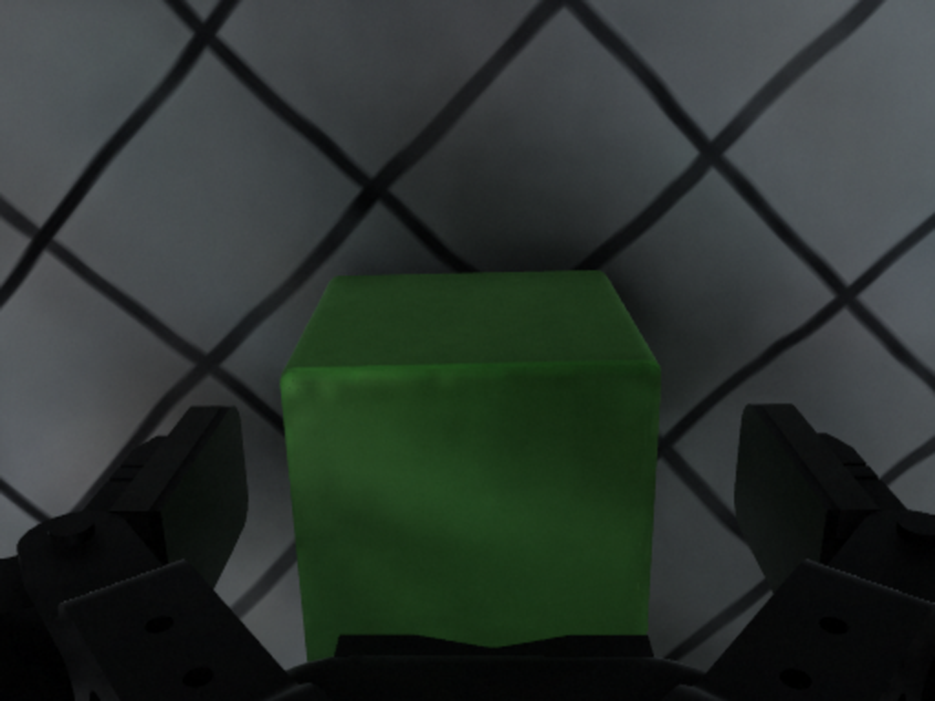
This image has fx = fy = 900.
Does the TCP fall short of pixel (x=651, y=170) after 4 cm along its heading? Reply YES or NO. NO
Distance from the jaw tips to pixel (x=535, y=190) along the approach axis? ~2.1 cm
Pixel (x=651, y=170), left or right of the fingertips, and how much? 2.8 cm to the right
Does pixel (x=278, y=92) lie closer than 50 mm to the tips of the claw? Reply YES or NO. NO
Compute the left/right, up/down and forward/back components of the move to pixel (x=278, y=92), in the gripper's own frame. 3.7 cm to the left, 5.7 cm up, 2.0 cm forward
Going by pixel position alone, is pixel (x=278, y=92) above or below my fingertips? above
